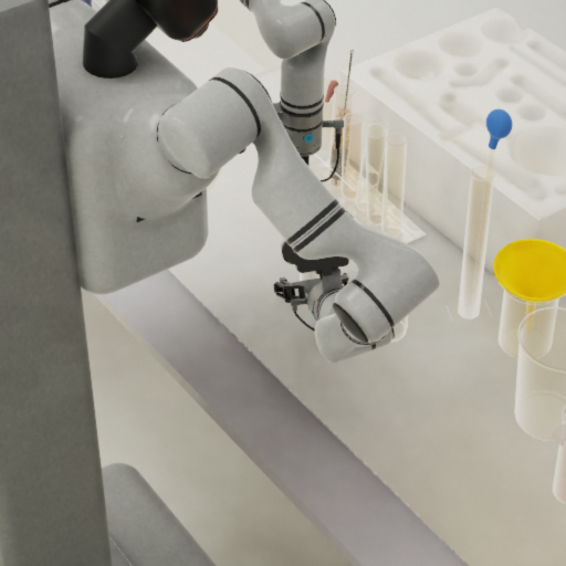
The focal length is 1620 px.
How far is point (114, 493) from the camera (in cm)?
263.0
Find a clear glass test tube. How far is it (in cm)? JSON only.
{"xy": [394, 191], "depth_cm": 234.3}
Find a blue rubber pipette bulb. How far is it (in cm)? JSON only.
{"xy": [499, 116], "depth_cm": 205.5}
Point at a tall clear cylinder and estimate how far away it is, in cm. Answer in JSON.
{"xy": [475, 239], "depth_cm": 218.3}
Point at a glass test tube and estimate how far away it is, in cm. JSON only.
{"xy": [355, 124], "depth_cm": 237.5}
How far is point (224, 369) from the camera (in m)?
2.213
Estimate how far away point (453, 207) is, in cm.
237.0
